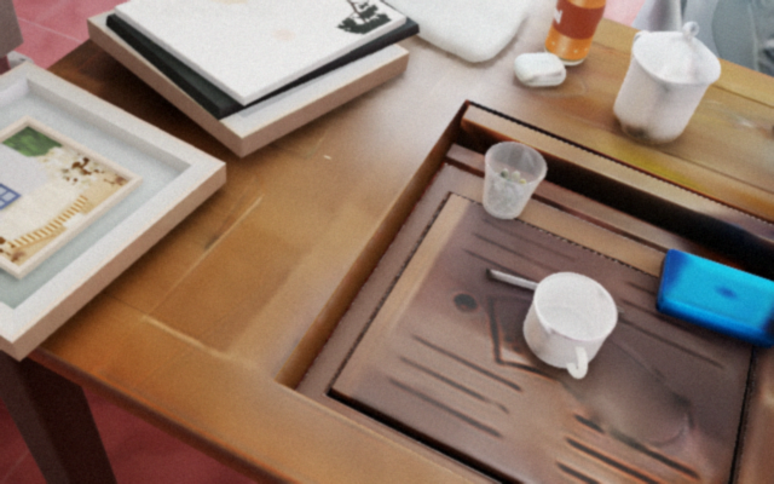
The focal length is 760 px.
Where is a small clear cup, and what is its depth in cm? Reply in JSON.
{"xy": [514, 159], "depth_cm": 83.2}
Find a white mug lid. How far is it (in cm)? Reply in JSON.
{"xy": [689, 65], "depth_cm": 80.7}
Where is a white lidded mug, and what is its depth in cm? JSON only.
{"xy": [659, 115], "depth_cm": 84.5}
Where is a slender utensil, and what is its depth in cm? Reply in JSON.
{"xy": [506, 278], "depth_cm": 77.2}
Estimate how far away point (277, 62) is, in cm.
80.2
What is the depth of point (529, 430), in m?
0.671
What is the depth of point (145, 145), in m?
0.746
